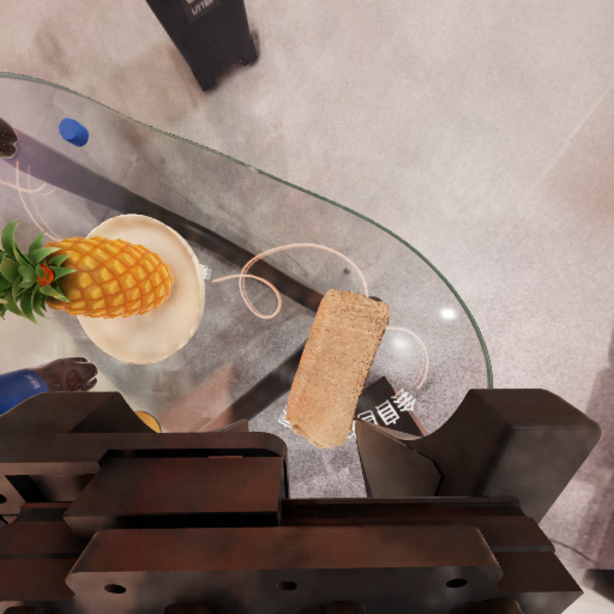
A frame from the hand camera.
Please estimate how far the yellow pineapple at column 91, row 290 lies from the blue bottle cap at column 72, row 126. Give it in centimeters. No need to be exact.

27 cm

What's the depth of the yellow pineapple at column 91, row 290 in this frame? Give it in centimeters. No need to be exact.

Around 20 cm.

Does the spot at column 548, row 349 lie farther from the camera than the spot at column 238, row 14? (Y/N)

Y

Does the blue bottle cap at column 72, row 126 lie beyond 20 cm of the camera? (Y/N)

Y

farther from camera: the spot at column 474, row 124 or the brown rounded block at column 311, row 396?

Looks like the spot at column 474, row 124.

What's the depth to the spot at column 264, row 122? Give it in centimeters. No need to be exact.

Close to 64 cm.

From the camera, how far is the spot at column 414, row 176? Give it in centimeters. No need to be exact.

Depth: 61 cm.

